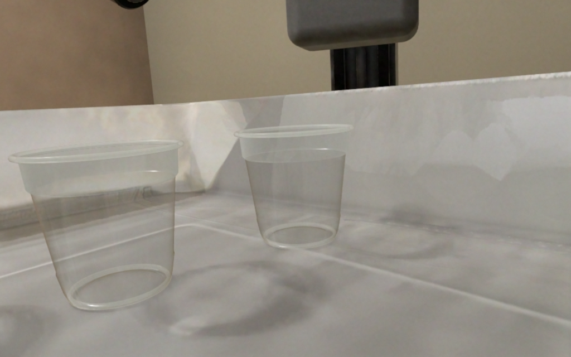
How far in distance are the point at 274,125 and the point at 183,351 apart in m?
0.158

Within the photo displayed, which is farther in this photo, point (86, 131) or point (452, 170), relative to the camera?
point (86, 131)

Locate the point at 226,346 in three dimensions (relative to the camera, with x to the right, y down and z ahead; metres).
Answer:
(-0.014, 0.039, 0.094)

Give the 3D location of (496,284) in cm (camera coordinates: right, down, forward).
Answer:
(6.0, 3.0, 11.7)

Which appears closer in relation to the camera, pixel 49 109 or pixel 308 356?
pixel 308 356

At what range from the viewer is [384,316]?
0.103m

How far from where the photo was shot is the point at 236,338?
3.82 inches

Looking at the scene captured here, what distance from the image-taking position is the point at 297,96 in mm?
224

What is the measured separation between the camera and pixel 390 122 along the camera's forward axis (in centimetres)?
18.8

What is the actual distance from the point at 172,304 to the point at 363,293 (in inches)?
2.15

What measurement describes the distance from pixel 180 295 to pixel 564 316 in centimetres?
10.1

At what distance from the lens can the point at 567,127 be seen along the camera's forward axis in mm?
144

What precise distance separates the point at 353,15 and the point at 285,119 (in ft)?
1.101

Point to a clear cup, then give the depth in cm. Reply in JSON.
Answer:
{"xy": [97, 232], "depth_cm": 10.7}

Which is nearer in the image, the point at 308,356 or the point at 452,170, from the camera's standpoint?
the point at 308,356

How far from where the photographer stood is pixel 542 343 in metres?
0.088

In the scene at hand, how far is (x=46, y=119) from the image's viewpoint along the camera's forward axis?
0.758ft

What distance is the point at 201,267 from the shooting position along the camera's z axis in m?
0.142
